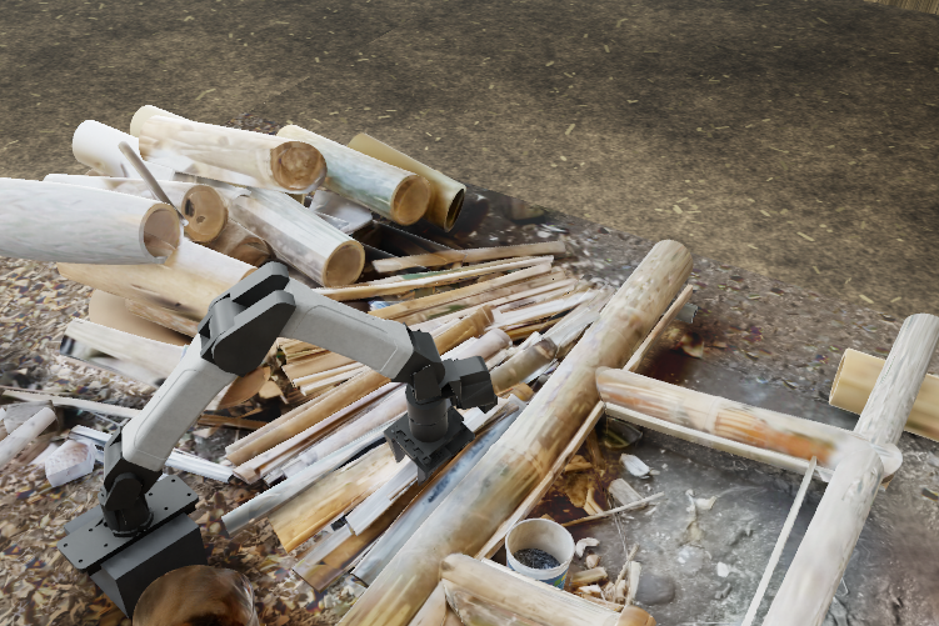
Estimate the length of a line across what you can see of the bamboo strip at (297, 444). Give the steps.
True span ≈ 26.6 cm
Edges: (238, 478), (378, 400)
Span in the image = √((378 - 238)² + (478 - 400)²) = 160 px
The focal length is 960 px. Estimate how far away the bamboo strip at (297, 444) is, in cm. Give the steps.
Distance from the camera = focal length × true span / span in the image = 960 × 26.6 / 160 = 159.6 cm
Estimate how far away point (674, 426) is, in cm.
156.4
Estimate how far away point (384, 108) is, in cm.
261.8
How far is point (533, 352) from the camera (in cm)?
166.0
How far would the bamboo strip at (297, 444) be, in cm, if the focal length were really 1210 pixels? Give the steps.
Distance from the camera = focal length × true span / span in the image = 1210 × 26.6 / 160 = 201.2 cm
